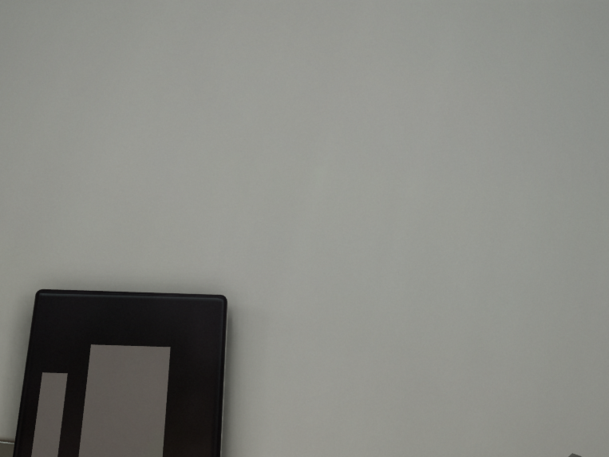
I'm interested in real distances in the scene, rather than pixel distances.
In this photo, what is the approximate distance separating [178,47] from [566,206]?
0.10m

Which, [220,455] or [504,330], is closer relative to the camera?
[220,455]

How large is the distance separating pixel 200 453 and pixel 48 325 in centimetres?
4.1

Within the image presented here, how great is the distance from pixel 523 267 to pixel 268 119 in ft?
0.22

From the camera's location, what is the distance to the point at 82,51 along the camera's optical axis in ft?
0.70

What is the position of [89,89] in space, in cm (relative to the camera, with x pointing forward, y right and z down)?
(20.8, -5.2, -3.3)

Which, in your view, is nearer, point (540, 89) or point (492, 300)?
point (492, 300)

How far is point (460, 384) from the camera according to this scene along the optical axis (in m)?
0.18

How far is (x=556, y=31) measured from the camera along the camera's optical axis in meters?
0.22

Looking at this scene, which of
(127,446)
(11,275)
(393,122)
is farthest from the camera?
(393,122)

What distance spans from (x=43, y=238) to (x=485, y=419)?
10.3 centimetres

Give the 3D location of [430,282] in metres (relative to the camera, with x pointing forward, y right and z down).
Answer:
(0.193, 0.028, 0.012)

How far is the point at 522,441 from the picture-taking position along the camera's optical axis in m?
0.18

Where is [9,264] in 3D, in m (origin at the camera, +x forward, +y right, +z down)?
(0.189, -0.065, 0.008)

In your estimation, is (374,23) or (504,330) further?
(374,23)

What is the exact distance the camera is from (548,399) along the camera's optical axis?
0.18 metres

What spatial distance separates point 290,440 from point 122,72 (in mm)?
97

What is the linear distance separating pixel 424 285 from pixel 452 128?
0.04 m

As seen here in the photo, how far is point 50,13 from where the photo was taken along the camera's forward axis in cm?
21.6

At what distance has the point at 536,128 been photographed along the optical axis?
0.21 metres

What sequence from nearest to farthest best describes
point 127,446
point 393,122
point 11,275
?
point 127,446, point 11,275, point 393,122

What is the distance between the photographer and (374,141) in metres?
0.21

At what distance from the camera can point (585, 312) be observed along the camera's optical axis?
193mm
